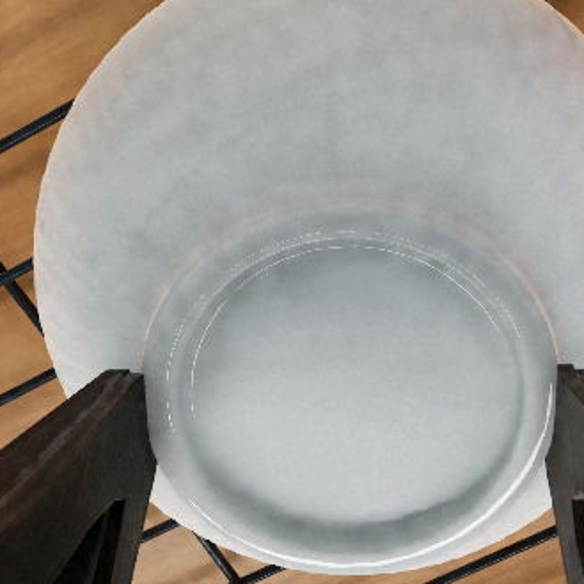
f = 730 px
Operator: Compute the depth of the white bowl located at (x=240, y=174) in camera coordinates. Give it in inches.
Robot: In this image, the depth of the white bowl located at (x=240, y=174) is roughly 3.6 in.
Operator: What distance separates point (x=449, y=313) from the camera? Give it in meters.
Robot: The depth of point (x=449, y=313) is 0.090 m.
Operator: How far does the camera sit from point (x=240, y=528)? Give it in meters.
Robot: Looking through the camera, point (x=240, y=528) is about 0.101 m away.
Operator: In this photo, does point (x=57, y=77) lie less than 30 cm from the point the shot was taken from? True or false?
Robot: True.
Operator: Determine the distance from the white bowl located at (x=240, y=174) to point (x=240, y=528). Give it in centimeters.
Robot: The Euclidean distance from the white bowl located at (x=240, y=174) to point (x=240, y=528) measures 4.6 cm.
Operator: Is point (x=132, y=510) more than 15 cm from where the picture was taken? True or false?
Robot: False.
